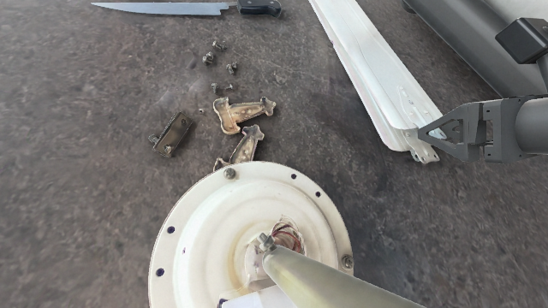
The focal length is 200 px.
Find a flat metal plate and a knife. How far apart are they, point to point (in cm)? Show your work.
Flat metal plate: pixel (168, 138), depth ≈ 25.0 cm
Knife: pixel (159, 8), depth ≈ 33.5 cm
Difference across the image ≈ 23.7 cm
Depth difference = 33.5 - 25.0 = 8.5 cm
Total distance = sqrt(difference across the image^2 + depth difference^2) = sqrt(23.7^2 + 8.5^2) = 25.2 cm
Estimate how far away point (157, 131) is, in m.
0.260
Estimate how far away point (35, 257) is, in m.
0.190
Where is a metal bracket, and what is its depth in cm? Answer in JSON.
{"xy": [229, 125], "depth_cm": 28.0}
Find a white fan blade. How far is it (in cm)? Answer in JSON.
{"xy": [387, 85], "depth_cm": 33.4}
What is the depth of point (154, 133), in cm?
25.8
